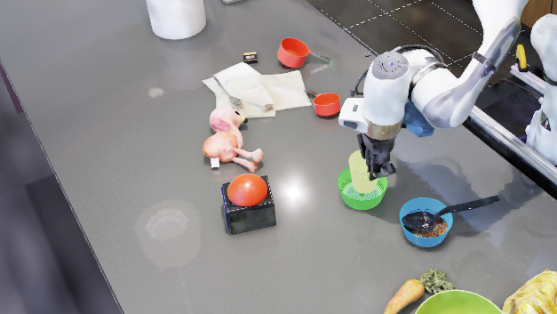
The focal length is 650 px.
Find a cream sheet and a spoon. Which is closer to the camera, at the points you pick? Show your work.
Cream sheet: at (234, 78), depth ≈ 190.3 cm
Spoon: at (410, 221), depth ≈ 147.3 cm
Depths: 147.3 < 190.3
Answer: spoon
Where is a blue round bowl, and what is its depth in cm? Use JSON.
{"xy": [425, 206], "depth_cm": 150.5}
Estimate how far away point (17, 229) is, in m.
2.644
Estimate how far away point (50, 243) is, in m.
2.591
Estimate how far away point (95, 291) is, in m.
2.419
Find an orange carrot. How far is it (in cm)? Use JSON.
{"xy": [413, 289], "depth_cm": 131.3}
